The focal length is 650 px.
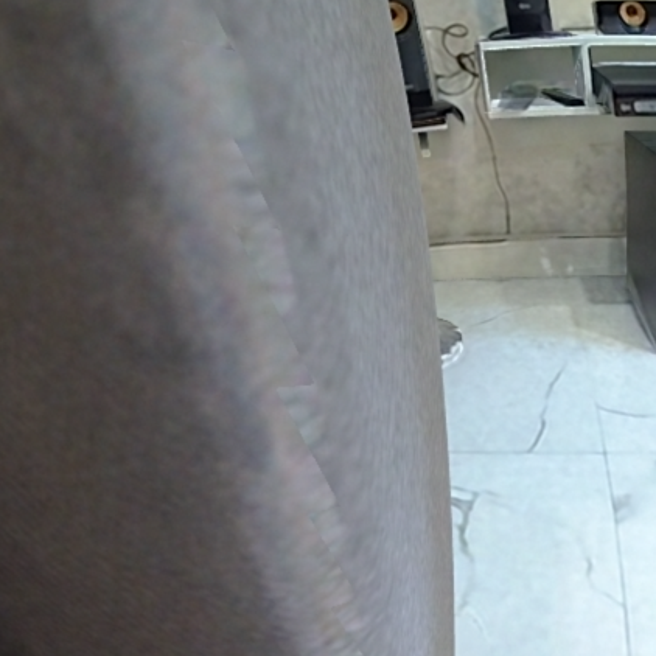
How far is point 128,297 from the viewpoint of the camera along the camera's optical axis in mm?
98

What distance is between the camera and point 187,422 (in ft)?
0.353

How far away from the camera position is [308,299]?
10.5cm

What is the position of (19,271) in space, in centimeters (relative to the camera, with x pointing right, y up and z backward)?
(-5.1, 1.1, -10.0)

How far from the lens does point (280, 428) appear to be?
0.109m

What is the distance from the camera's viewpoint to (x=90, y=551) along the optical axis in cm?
13.4

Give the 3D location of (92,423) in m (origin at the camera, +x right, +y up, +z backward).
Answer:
(-0.044, -0.017, -0.113)

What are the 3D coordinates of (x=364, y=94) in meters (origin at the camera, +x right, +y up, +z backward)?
(0.009, 0.054, -0.144)

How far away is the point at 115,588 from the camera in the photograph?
0.455 feet

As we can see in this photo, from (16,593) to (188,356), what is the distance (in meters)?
0.107

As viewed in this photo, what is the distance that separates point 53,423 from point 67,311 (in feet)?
0.089

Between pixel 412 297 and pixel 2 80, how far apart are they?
12.9 cm

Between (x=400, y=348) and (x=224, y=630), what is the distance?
3.20 inches

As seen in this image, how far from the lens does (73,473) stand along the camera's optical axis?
12.2 centimetres

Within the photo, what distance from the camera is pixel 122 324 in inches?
3.97

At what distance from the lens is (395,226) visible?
167 millimetres
